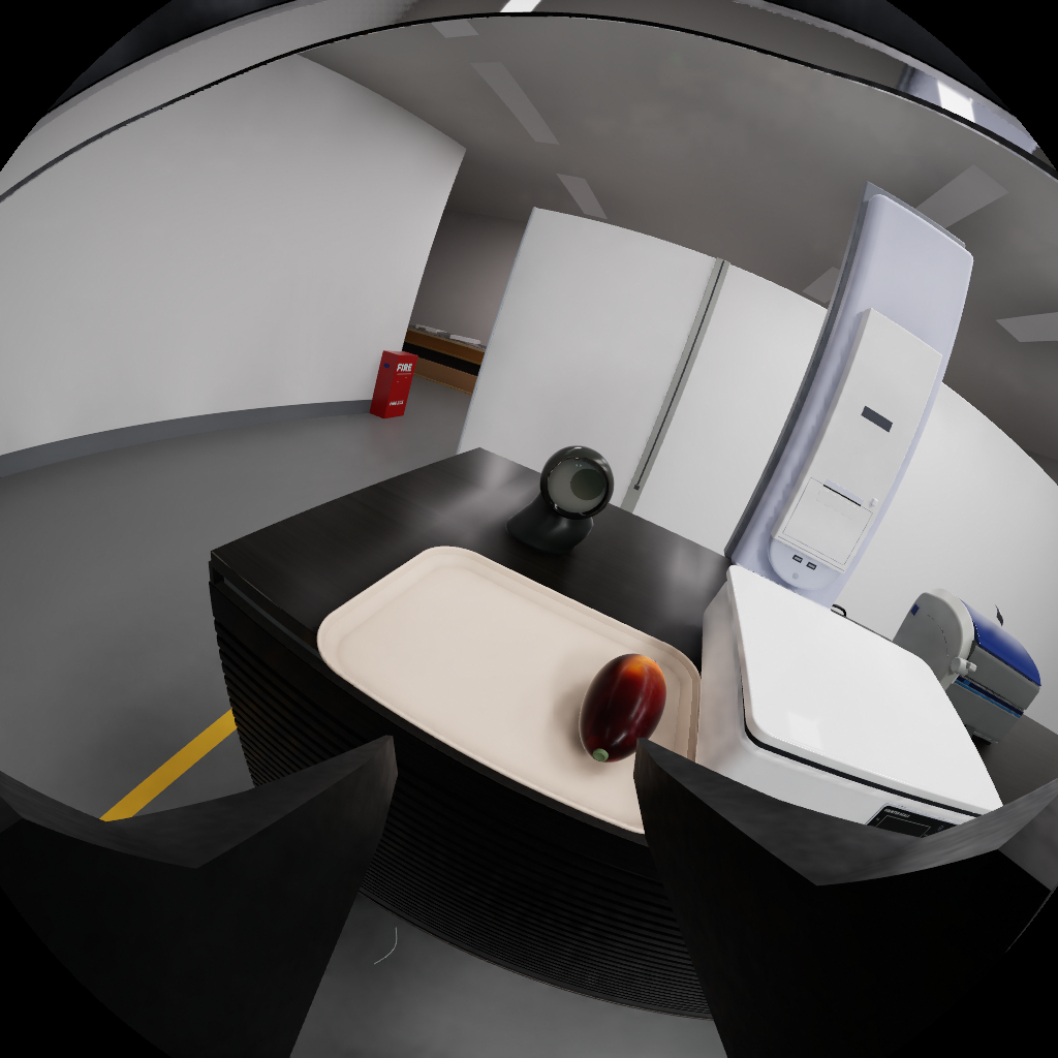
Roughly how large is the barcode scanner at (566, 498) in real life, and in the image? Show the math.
Actual size ≈ 15.8 cm
Edge pixels: (533, 549), (597, 452)
Size in pixels = √((597 − 533)² + (549 − 452)²) = 116 px
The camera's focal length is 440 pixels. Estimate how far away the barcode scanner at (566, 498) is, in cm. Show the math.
Depth = focal length × actual size / size in pixels = 440 × 15.8 / 116 = 59.9 cm
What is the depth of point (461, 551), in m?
0.51
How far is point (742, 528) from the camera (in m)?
0.80
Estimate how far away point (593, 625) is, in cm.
47.6
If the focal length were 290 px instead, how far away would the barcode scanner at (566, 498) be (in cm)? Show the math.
Depth = focal length × actual size / size in pixels = 290 × 15.8 / 116 = 39.5 cm
